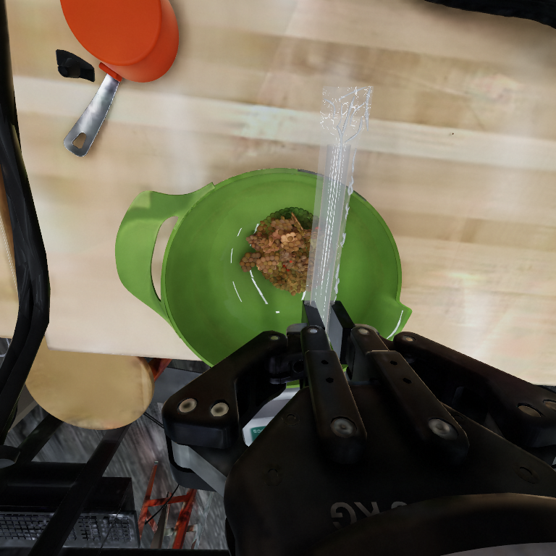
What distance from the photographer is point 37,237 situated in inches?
3.64

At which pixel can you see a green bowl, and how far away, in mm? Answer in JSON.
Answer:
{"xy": [239, 312], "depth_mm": 289}

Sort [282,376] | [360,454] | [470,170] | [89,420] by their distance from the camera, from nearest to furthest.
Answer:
[360,454] < [282,376] < [470,170] < [89,420]

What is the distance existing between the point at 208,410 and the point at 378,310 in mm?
198

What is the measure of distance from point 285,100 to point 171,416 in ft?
0.862

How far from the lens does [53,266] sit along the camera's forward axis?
0.292 m

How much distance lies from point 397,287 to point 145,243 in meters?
0.198

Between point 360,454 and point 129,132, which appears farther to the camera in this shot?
point 129,132

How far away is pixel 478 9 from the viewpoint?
201mm

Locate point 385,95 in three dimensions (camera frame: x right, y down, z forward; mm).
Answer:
(98, -165, 241)

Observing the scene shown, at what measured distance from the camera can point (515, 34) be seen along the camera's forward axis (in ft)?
0.745

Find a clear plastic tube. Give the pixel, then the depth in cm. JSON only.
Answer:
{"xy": [339, 108], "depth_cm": 11.9}

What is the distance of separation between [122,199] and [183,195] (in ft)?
0.422

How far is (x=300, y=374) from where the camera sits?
0.123 meters

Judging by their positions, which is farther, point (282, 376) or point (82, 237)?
point (82, 237)

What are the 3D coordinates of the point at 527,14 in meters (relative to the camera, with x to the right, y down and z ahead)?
(0.183, -0.193, 0.195)

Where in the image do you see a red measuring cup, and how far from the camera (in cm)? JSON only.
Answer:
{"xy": [127, 27], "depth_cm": 19.2}

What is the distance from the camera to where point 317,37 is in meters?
0.225

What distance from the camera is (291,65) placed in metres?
0.232

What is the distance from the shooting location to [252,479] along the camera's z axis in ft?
0.200
